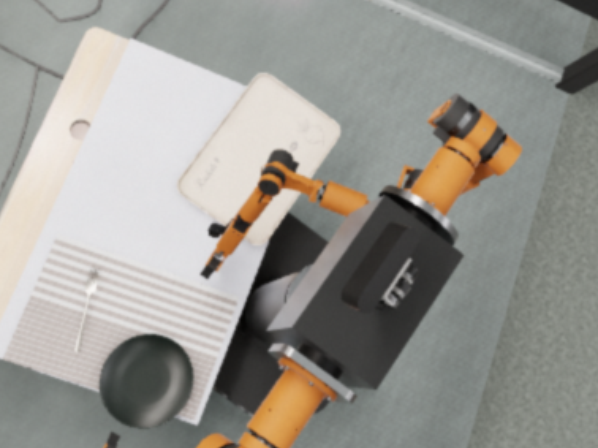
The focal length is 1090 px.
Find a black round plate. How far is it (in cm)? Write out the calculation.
Location: (144, 398)
Edge pixels: (147, 334), (147, 429)
Apparent size = 429 - 334 = 95 px
Physical size: about 20.8 cm
Depth = focal length * physical size / apparent size = 1090 * 20.8 / 95 = 238.7 cm
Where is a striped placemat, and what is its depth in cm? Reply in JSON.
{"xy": [151, 299], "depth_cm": 255.0}
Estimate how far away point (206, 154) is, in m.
2.67
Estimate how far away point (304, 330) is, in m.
1.80
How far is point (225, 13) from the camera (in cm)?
340.5
